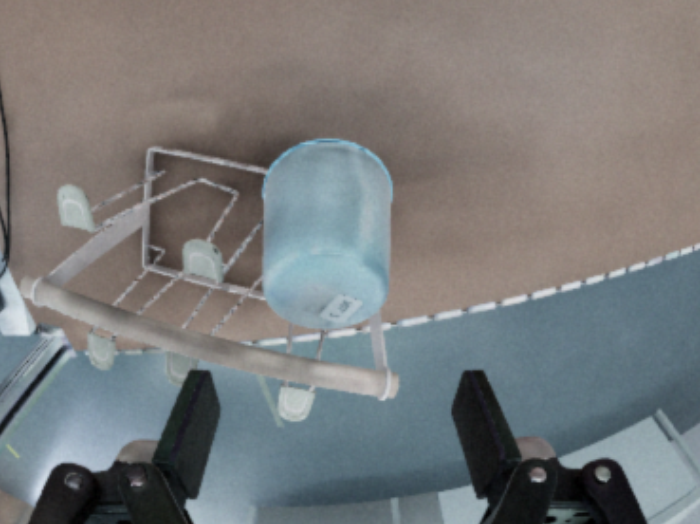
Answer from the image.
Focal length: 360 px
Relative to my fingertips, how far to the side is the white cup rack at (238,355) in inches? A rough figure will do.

2 left

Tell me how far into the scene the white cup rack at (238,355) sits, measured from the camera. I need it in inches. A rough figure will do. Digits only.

7

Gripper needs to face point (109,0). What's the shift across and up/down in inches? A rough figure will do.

9 left, then 8 up

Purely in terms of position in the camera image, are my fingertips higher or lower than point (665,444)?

higher

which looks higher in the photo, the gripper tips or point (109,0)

point (109,0)

